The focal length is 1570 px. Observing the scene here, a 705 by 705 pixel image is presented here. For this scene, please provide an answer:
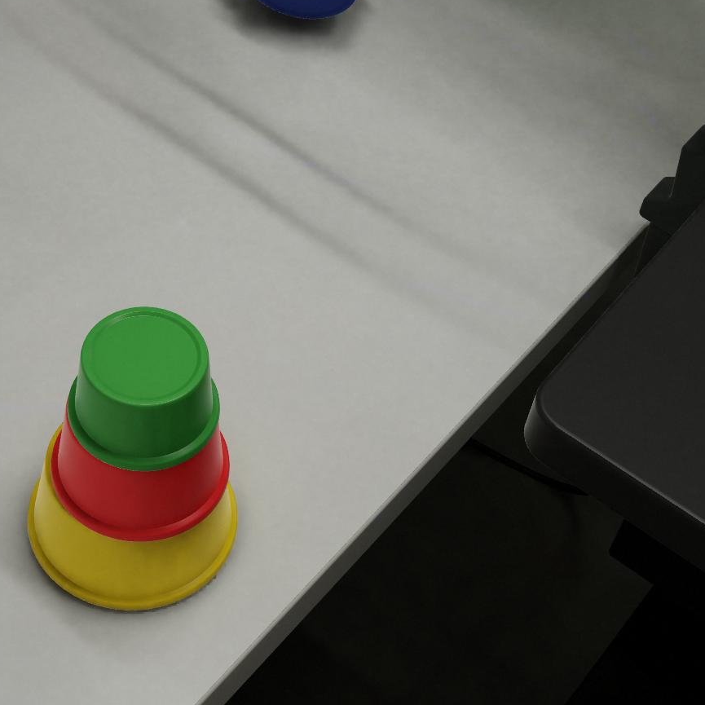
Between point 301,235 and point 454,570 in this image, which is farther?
point 454,570

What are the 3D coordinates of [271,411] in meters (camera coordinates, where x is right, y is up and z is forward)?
(-0.036, -0.026, 0.702)

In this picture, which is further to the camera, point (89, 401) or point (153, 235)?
point (153, 235)

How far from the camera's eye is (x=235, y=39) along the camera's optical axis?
851 mm

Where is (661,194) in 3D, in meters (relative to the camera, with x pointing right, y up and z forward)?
(0.149, 0.076, 0.761)

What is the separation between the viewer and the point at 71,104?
31.75 inches

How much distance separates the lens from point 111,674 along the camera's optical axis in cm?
61.6

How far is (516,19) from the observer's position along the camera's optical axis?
888 millimetres

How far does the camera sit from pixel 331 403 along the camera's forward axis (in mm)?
709

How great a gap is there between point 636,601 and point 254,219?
0.767 metres

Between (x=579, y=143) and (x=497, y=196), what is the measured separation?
6.4 centimetres

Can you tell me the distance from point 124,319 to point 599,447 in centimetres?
18.1

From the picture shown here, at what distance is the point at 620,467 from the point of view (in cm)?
57.8

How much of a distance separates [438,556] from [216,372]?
0.742 metres

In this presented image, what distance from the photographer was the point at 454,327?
29.31 inches

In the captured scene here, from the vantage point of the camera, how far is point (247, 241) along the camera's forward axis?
763mm

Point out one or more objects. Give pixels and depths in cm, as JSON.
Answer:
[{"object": "small green cup", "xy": [119, 411], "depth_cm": 55.7}, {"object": "red cup", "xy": [204, 476], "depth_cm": 60.0}]

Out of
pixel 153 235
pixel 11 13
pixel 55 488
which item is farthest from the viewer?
pixel 11 13
